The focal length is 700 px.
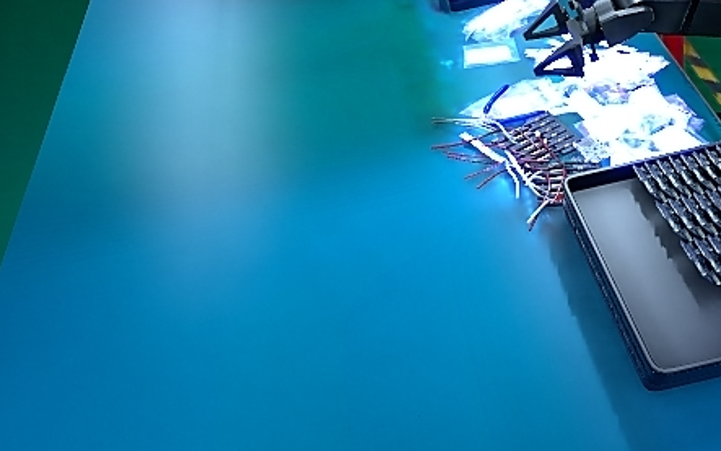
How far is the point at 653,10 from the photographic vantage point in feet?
3.466

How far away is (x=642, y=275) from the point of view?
849mm

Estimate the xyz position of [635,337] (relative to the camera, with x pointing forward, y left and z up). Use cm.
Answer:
(76.7, -31.1, -12.6)

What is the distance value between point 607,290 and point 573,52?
41.1 cm

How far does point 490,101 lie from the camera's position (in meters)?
1.210

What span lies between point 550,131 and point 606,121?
0.090 meters

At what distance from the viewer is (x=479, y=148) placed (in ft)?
3.732

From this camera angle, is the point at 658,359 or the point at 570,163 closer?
the point at 658,359

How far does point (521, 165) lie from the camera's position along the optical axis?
1104 millimetres

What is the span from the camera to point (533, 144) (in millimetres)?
1116

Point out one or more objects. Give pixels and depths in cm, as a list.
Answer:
- translucent bag (523,98): 121.1 cm

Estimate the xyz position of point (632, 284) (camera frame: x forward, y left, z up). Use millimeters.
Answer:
(844, -338, -73)

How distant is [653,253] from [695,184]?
0.133 metres

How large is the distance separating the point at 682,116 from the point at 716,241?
33.7 cm

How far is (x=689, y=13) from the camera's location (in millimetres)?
1077

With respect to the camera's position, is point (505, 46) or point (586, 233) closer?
point (586, 233)

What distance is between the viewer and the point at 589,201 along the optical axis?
0.948 meters
